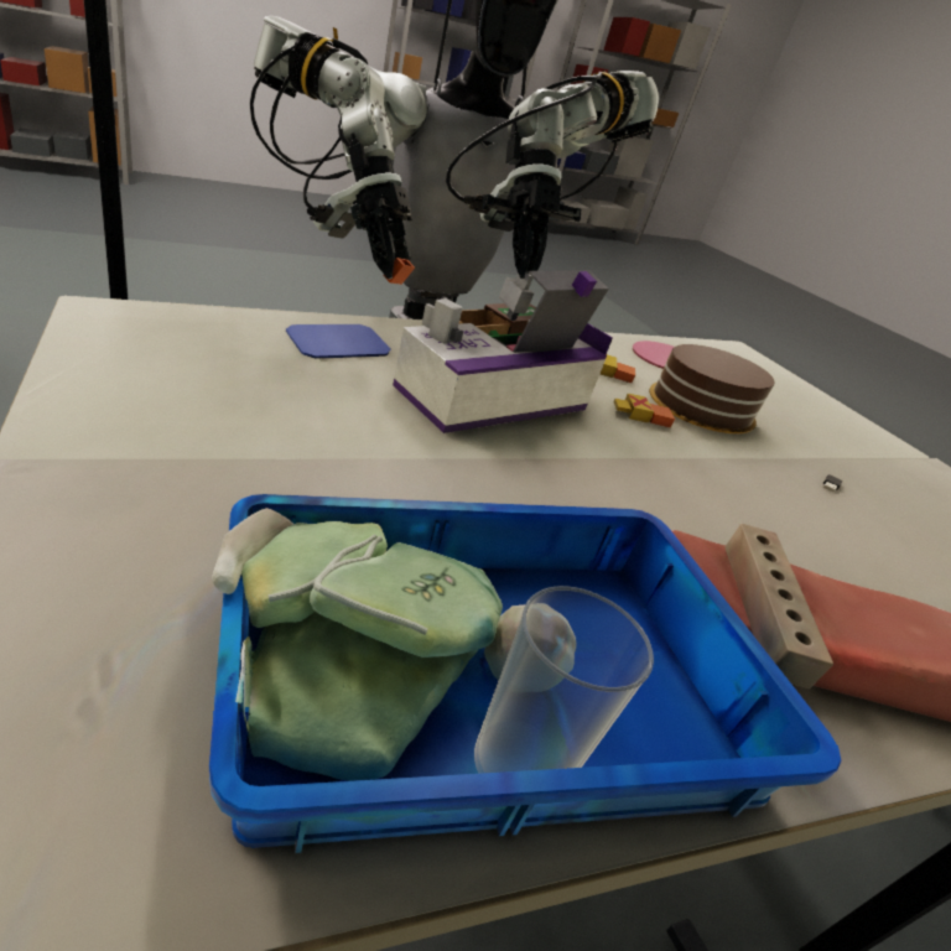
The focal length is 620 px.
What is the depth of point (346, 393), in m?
0.766
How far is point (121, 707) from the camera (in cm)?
38.1
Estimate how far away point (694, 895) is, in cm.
109.3
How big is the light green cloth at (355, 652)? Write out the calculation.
Real size ≈ 16.5 cm
Opposite edges: (323, 775), (385, 540)
Size in pixels = √((385 - 323)² + (775 - 540)²) = 243 px
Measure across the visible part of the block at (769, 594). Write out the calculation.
Real size ≈ 14.6 cm
Opposite edges: (739, 525), (810, 688)
Size in pixels = √((810 - 739)² + (688 - 525)²) = 178 px
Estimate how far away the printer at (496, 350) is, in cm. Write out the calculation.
Real size ≈ 27.5 cm
Opposite edges: (396, 367), (605, 333)
Size in pixels = √((605 - 396)² + (367 - 333)²) = 212 px
Distance from the camera = focal length · real size / size in pixels = 620 · 27.5 / 212 = 80.4 cm
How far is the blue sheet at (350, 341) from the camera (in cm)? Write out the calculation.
Real size ≈ 13.6 cm
Opposite edges: (293, 341), (384, 341)
Size in pixels = 384 - 293 = 91 px
Distance from the camera = focal length · real size / size in pixels = 620 · 13.6 / 91 = 92.7 cm
